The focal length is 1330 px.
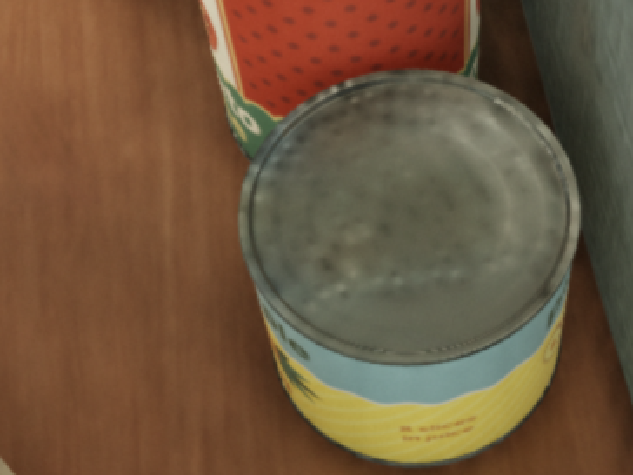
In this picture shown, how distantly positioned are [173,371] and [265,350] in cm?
2.1

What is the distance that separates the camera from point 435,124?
259mm

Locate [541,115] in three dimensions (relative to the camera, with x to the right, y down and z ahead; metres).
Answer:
(0.055, -0.030, 0.323)

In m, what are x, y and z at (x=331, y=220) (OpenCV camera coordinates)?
(0.003, -0.003, 0.251)

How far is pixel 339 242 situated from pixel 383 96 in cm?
3.4

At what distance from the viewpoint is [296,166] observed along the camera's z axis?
0.844 ft

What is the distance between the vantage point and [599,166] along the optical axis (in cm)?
28.2

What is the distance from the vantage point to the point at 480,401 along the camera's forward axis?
25.5cm

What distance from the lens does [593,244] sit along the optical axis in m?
0.301

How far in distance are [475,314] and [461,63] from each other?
73 mm

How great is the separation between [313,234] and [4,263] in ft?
0.314

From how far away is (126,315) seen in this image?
304mm

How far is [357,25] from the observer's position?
0.257 m

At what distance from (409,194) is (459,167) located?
0.037 ft

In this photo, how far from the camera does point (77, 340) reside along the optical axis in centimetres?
30.2

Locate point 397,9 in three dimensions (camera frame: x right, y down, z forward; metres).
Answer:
(0.016, -0.044, 0.256)

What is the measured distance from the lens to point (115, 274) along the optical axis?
1.014 ft
